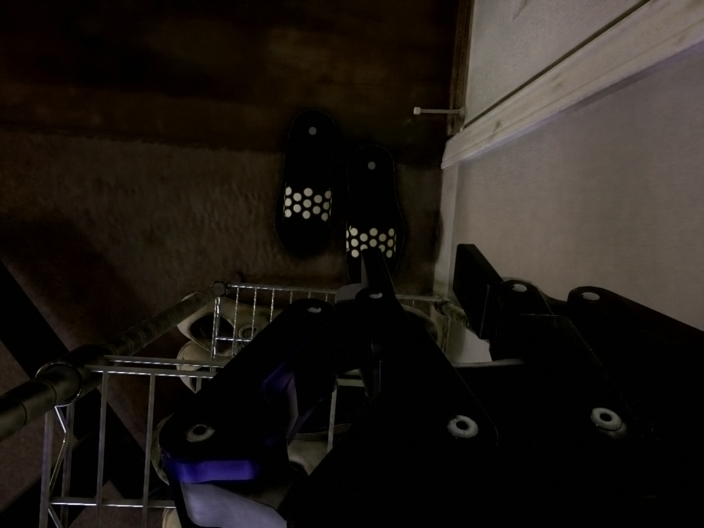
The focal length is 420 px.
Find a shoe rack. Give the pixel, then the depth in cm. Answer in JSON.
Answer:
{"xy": [76, 379], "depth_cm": 26.7}

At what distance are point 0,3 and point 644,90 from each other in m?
1.053

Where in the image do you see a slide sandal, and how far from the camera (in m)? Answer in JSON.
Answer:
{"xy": [299, 190], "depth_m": 0.791}

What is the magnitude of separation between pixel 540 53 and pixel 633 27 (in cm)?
19.4

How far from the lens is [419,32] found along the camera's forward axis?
84.9 centimetres

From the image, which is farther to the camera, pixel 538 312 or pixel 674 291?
pixel 674 291

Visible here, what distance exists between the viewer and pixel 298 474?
0.077 meters

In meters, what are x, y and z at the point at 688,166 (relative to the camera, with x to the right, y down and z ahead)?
(0.241, -0.070, 0.301)

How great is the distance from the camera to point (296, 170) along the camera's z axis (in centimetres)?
82.4

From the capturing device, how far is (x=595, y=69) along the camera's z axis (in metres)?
0.394

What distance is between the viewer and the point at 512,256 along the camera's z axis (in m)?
0.561

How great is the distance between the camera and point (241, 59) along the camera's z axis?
0.825 metres

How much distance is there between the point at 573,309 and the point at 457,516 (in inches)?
3.07

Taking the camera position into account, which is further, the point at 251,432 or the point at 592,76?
the point at 592,76

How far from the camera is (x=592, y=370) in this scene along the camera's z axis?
3.34 inches

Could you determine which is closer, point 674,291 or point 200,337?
point 674,291

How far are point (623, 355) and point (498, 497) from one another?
7.4 centimetres

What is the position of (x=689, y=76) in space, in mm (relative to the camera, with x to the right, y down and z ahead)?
(245, -137, 306)

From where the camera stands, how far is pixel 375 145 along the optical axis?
0.830 meters
